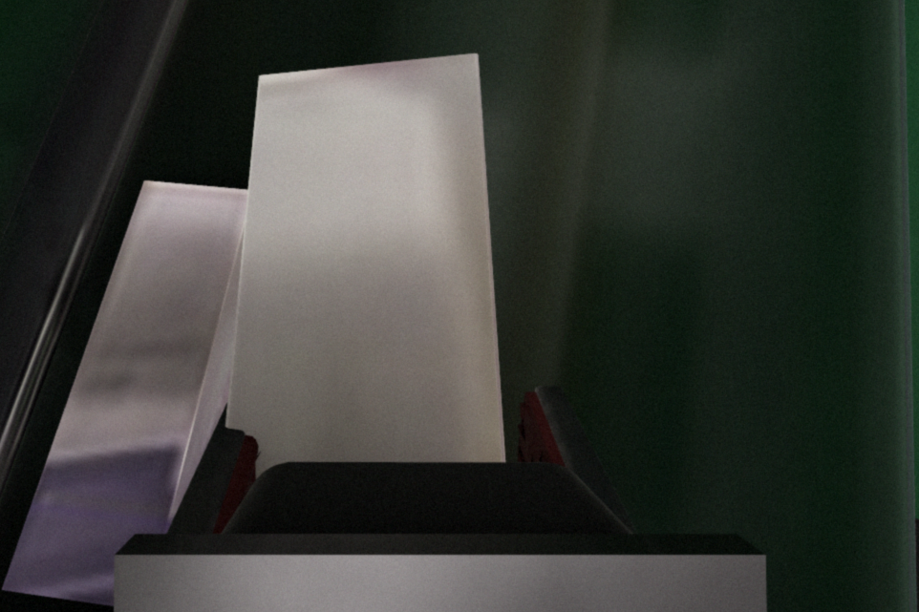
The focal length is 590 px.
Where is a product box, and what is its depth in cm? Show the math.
Location: (359, 242)
Edges: (239, 274), (491, 257)
Size in the image = sqrt((491 - 239)^2 + (274 - 257)^2) = 253 px
Physical size ≈ 4.9 cm
Distance = focal length * physical size / size in the image = 590 * 4.9 / 253 = 11.4 cm
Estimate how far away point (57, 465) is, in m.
0.209
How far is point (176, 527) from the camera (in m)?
0.085
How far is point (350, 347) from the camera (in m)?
0.108
